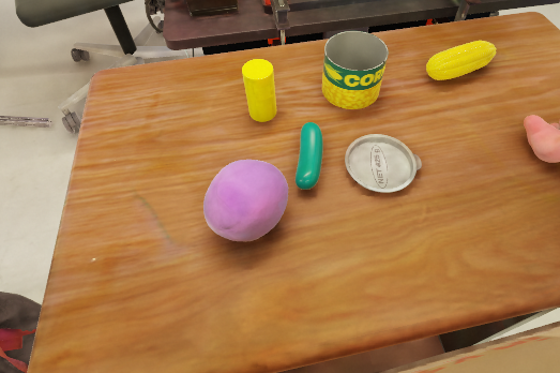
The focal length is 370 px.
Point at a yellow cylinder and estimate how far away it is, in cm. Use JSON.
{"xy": [257, 88], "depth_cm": 34.8}
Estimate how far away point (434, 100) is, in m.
0.401
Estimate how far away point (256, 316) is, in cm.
26.8
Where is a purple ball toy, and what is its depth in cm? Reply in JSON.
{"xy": [237, 205], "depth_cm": 26.6}
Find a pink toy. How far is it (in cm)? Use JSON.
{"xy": [547, 137], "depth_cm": 33.3}
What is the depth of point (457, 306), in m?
0.270
